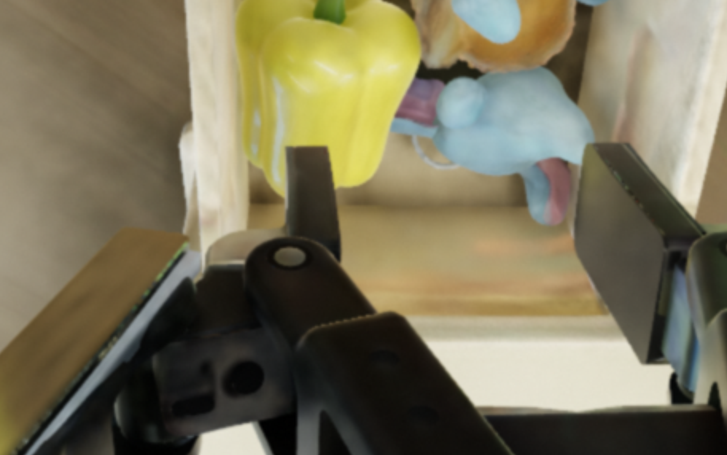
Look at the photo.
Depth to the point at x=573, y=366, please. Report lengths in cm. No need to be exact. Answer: It's roughly 24 centimeters from the lens.
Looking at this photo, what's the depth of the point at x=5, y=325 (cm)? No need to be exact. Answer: I'd estimate 38 centimeters.
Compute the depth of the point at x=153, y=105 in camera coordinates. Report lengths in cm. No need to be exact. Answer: The depth is 32 centimeters.
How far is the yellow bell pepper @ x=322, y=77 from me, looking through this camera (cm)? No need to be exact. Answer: It's roughly 24 centimeters from the lens.
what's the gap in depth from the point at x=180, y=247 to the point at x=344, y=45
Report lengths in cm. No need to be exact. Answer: Around 12 centimeters, I think.
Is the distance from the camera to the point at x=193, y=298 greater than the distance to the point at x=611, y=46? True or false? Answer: False
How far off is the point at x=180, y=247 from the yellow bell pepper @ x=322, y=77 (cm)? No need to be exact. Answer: Around 13 centimeters, point to point.
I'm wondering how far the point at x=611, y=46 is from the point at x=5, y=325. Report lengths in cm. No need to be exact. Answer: Looks like 25 centimeters.
